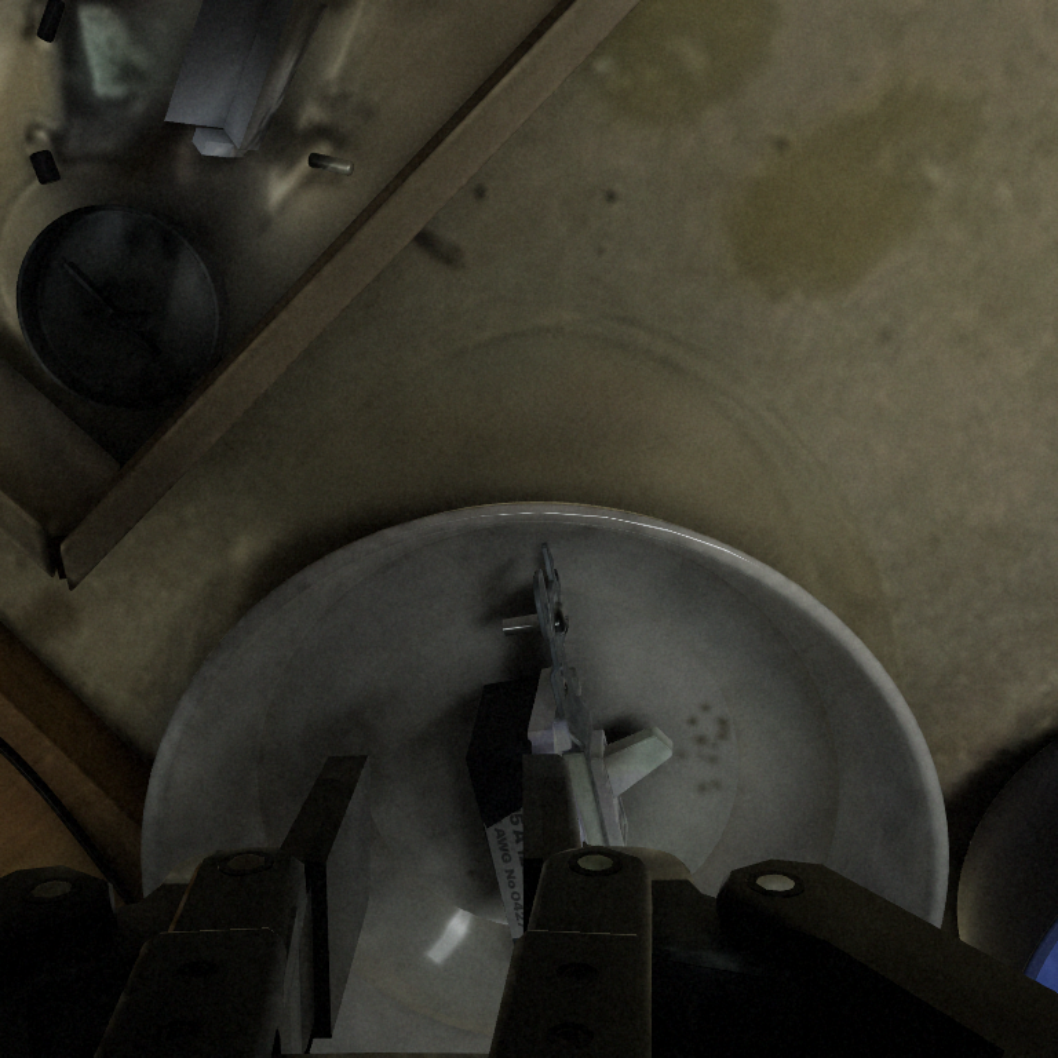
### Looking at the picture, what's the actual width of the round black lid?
Approximately 4 cm.

